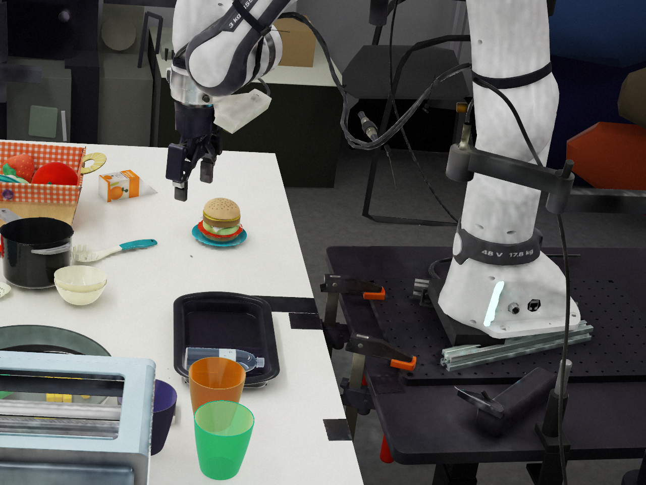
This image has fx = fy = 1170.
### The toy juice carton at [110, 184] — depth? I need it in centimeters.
219

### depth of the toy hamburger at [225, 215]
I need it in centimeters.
208

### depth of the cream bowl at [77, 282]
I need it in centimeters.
189

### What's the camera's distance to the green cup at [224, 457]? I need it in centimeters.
149

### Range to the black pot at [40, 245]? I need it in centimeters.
184

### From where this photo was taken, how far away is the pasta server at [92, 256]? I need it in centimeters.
198

